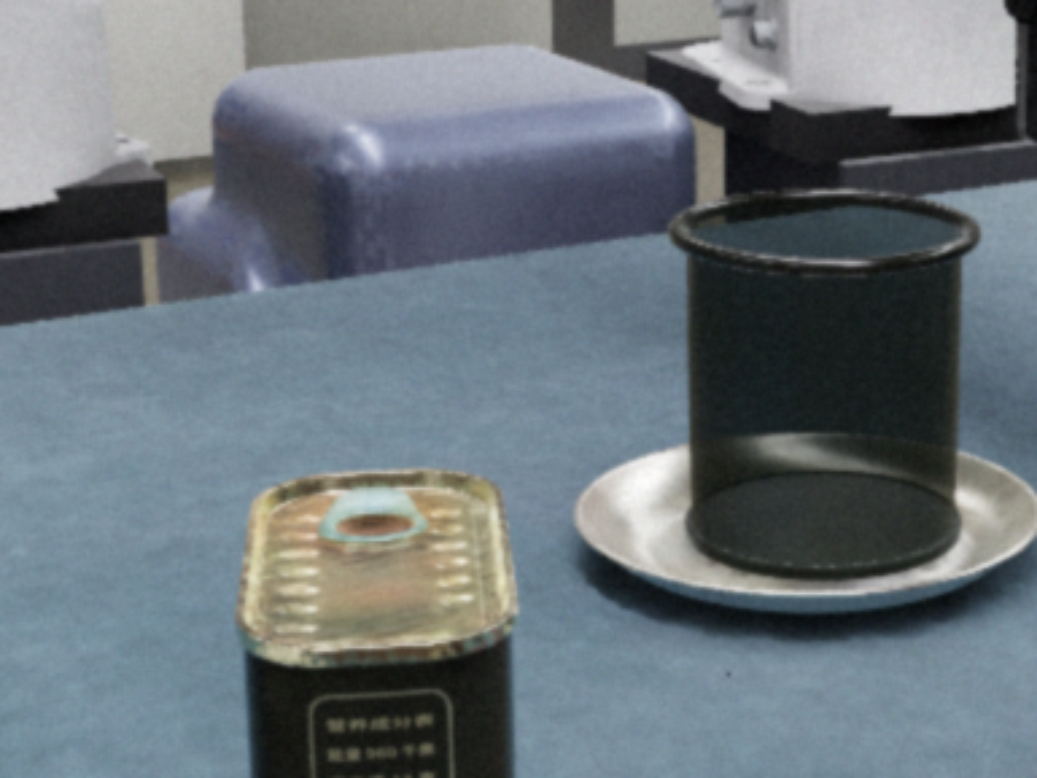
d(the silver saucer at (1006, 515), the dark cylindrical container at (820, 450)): 8.0 cm
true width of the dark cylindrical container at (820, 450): 7.9 cm
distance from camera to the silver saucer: 77.8 cm
